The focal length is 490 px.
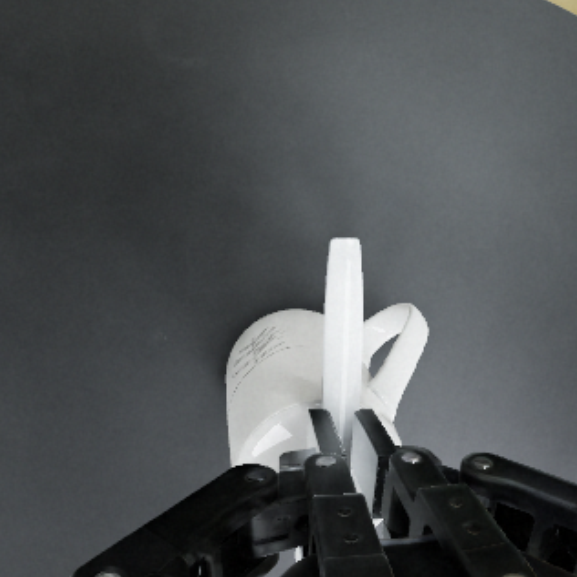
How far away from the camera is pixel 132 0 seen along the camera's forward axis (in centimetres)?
26.3

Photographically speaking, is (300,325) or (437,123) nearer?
(300,325)

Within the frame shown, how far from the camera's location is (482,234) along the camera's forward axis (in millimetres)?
301

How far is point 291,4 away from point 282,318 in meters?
0.193

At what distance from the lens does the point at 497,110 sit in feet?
0.950

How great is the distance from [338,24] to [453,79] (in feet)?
0.258

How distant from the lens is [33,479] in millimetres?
303

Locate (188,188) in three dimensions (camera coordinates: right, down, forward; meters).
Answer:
(-0.058, -0.059, 0.284)

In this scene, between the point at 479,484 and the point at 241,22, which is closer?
the point at 479,484

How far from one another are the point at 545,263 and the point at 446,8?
7.17 inches

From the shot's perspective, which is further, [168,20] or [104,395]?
[104,395]

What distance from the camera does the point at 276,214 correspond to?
0.952 feet

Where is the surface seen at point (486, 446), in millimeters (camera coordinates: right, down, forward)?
(144, 111, 324)

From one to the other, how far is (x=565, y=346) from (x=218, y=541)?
0.311m

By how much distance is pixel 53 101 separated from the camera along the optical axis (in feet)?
0.882

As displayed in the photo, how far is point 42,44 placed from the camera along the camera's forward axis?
0.861 ft

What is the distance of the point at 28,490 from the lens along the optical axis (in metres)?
0.304

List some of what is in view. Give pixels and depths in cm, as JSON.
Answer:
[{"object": "white spoon", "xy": [342, 258], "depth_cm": 15.4}]
